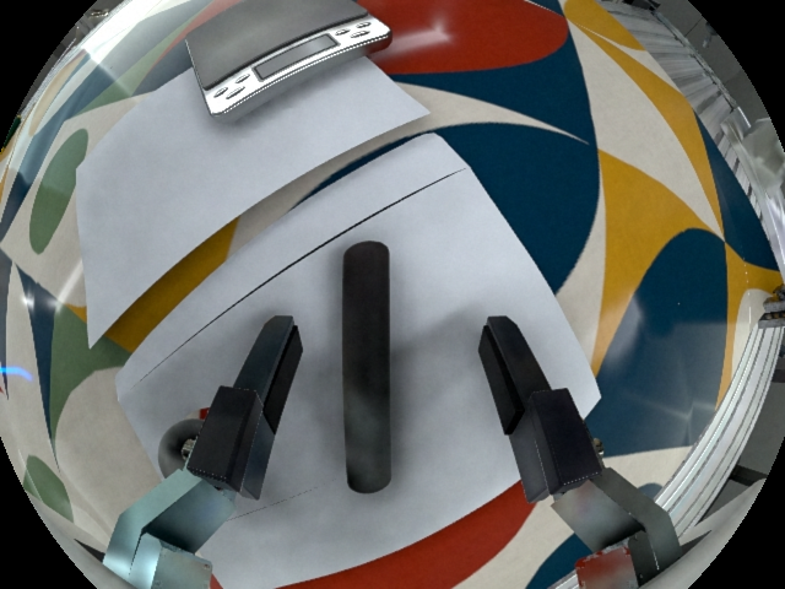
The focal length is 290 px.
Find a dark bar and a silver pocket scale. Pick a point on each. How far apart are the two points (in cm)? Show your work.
Dark bar: at (361, 350), depth ≈ 8.5 cm
Silver pocket scale: at (261, 65), depth ≈ 10.3 cm
Gap across the image ≈ 14.5 cm
Depth gap = 10.3 − 8.5 = 1.8 cm
Straight-line distance = √(gap across the image² + depth gap²) = √(14.5² + 1.8²) = 14.6 cm
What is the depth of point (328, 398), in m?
0.101
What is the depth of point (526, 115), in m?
0.118
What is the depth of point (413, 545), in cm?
9.6
